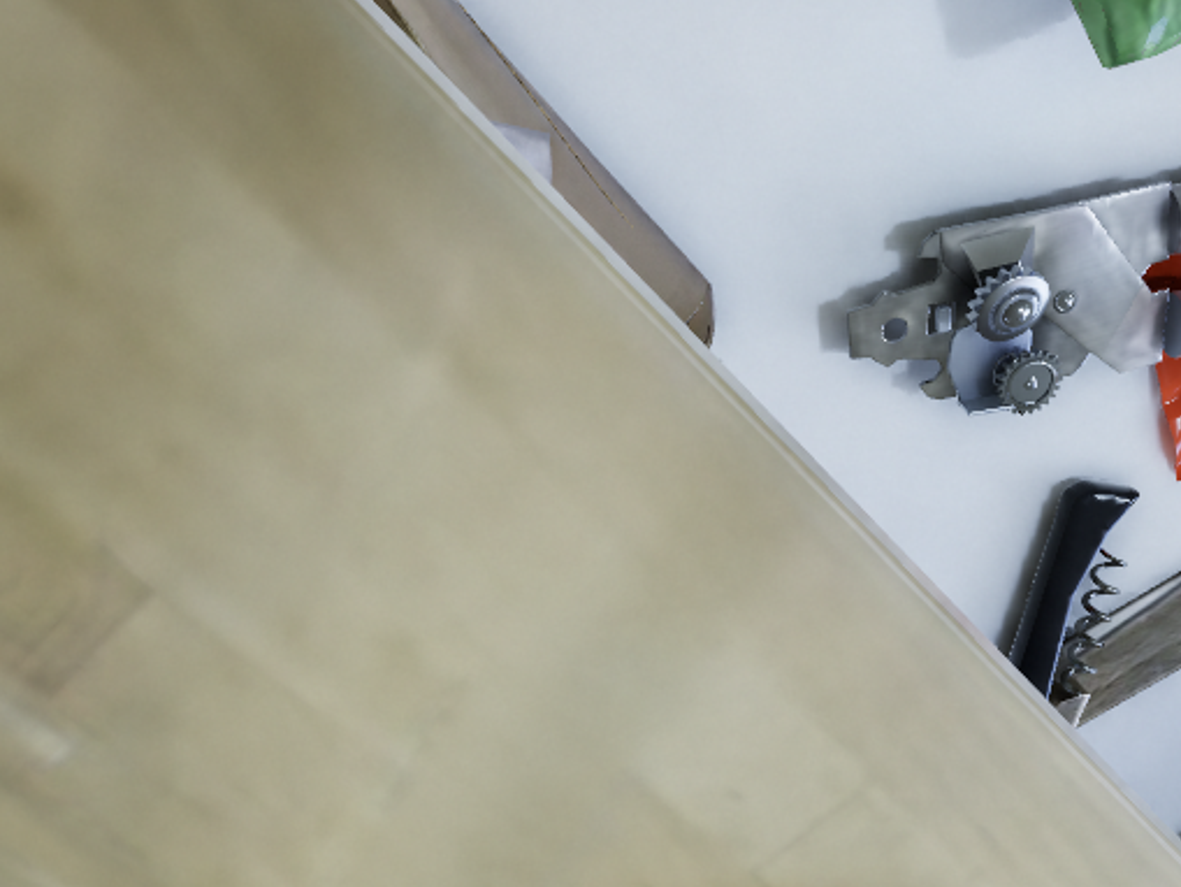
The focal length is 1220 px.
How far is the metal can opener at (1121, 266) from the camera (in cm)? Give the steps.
True size ≈ 4.7 cm
Edge pixels: (1106, 195), (1142, 366)
Apparent size = √((1142 − 1106)² + (366 − 195)²) = 175 px
Depth = focal length × true size / apparent size = 1220 × 4.7 / 175 = 32.8 cm
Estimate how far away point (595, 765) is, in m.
0.170
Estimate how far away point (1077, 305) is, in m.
0.316
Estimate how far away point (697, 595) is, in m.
0.158
